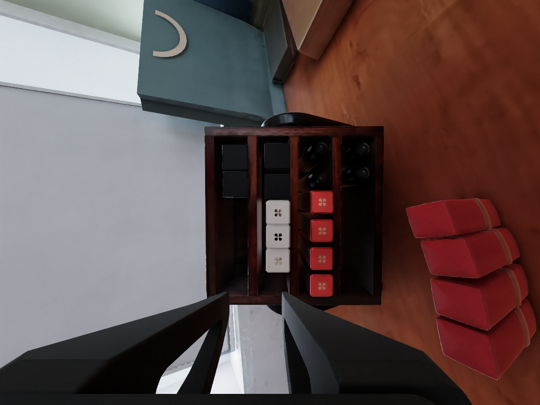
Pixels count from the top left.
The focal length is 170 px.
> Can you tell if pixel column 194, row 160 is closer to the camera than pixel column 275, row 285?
No
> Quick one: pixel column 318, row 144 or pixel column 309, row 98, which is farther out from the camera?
Pixel column 309, row 98
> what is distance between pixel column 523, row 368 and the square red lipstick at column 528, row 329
47 mm
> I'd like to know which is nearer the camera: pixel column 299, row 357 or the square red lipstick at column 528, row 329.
Pixel column 299, row 357
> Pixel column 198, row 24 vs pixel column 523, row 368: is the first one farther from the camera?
Yes
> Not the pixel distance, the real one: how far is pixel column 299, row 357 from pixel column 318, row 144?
144 mm
